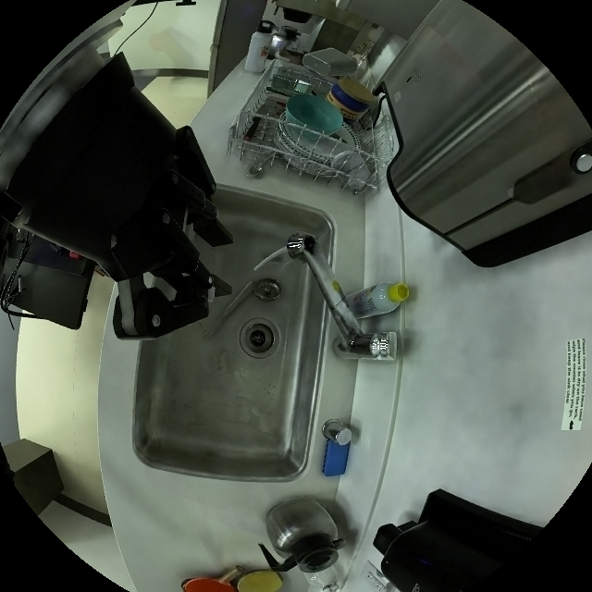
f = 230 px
Determine the distance from the steel coffee pot near (309, 531) to the clear plastic tub near (326, 63).
about 141.9 centimetres
What's the range from the camera to the utensil near (214, 327)?
about 61.2 centimetres
what is distance between the utensil near (214, 327) and the metal sink strainer near (271, 292)
about 19.0 centimetres
depth from camera for the steel coffee pot near (309, 531)
about 31.7 centimetres
Along the viewing direction, how far away is point (266, 419)?
about 59.9 centimetres
At what distance from the camera does the clear plastic tub near (326, 63) appear?
about 57.5 centimetres
